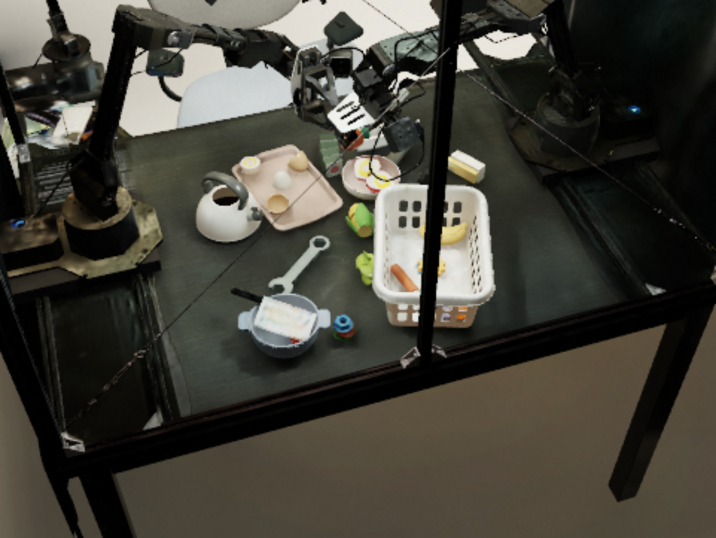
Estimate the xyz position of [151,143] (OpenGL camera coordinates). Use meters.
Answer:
(-0.435, 0.263, -2.046)

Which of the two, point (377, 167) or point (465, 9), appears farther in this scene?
point (465, 9)

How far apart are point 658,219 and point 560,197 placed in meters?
0.192

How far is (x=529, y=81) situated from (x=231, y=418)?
1077 mm

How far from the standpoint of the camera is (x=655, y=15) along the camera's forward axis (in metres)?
1.924

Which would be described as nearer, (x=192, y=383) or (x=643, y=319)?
(x=192, y=383)

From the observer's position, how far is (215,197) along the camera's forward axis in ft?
6.268

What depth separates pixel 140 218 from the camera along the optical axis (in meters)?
1.833

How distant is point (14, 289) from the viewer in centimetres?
171.8

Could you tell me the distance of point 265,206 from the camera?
6.287 ft

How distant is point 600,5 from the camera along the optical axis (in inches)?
79.33

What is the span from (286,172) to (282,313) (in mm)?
420

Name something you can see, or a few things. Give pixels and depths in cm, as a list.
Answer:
- white basket (448, 291): 176.5 cm
- toy wrench (289, 286): 176.6 cm
- toy pan (352, 181): 196.4 cm
- white kettle (237, 209): 182.1 cm
- toy cleaver (292, 327): 166.0 cm

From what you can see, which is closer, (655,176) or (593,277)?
(593,277)

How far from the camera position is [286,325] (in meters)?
1.662

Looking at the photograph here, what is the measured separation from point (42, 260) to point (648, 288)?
1.085m

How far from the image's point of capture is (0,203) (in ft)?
6.321

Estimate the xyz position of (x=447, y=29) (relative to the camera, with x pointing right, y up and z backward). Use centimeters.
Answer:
(10.6, 28.4, -115.1)
